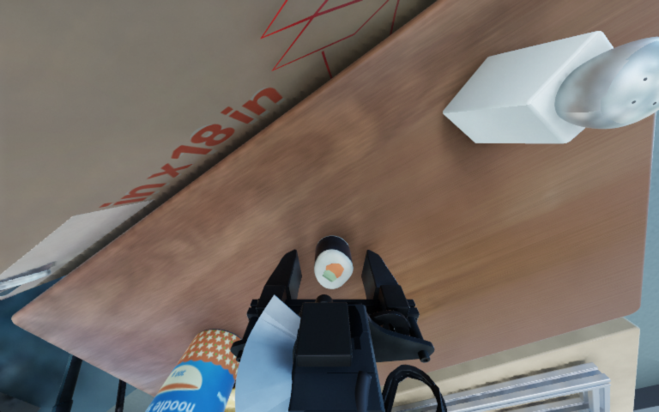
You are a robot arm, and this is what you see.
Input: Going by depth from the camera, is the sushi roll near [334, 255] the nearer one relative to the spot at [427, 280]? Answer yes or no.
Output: yes
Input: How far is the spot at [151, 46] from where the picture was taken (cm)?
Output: Roughly 6.0 centimetres.
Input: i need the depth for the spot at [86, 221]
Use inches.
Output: 5.6 inches, roughly.
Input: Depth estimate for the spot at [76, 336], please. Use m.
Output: Estimated at 0.225 metres.
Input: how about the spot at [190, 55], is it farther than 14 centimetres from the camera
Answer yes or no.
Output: no
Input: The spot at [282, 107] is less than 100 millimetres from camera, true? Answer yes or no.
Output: no
